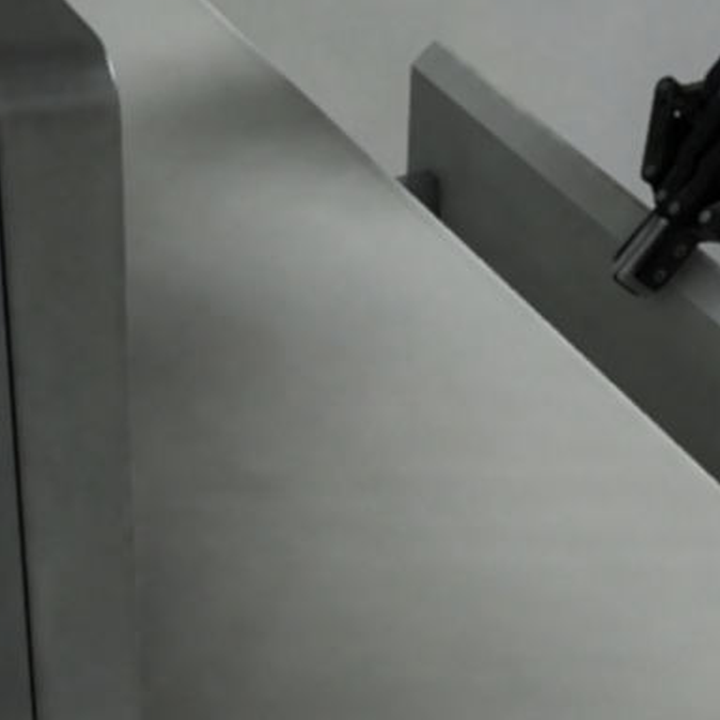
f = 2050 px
Looking at this photo, what's the depth of point (258, 386)? A rough figure will do. Tell me briefly.
Answer:
Estimated at 30 in.
Would you say point (365, 57) lies more than 30 in from where the camera is? Write 1 for yes and 0 for no.
Answer:
1
How far does point (570, 657) lie from the point of view of this shot? A rough figure will do. Tell me briefly.
Answer:
It's about 25 in away.
Find the depth of point (119, 125). A rough figure will do. Tell me briefly.
Answer:
15 in.
